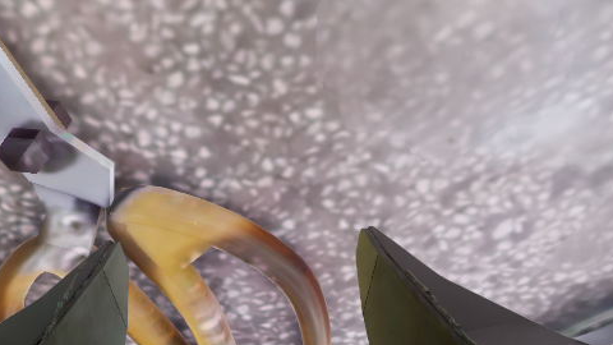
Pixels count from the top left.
Which way should the end effector shift to line up with the spot at pixel x=206, y=329, left or right? Answer: left
Left or right: where is the spot at pixel x=300, y=306 relative to the jaws? Answer: right
With 3.3 cm more along my pointing direction, would I still be short of the spot at pixel x=300, y=306? (yes/no) Answer: no
How deep is the spot at pixel x=206, y=329 relative to the fingertips, in the gripper's pointing direction, in cm? Answer: 1.4 cm
